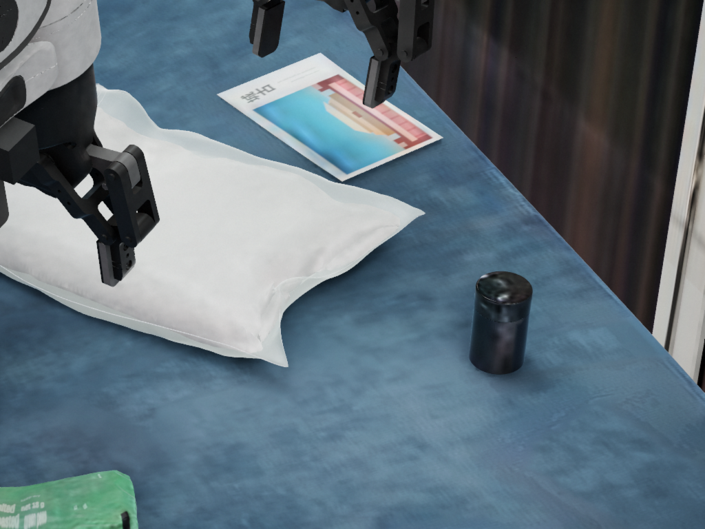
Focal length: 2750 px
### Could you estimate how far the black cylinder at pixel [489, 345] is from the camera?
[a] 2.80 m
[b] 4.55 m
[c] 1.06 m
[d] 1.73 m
d

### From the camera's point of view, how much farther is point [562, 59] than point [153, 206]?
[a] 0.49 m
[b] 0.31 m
a

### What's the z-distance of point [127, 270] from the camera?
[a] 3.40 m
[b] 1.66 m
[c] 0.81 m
b

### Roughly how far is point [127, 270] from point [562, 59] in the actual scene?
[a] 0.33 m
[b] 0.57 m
b

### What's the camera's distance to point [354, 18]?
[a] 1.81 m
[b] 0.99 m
a

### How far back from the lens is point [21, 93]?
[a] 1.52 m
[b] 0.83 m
a

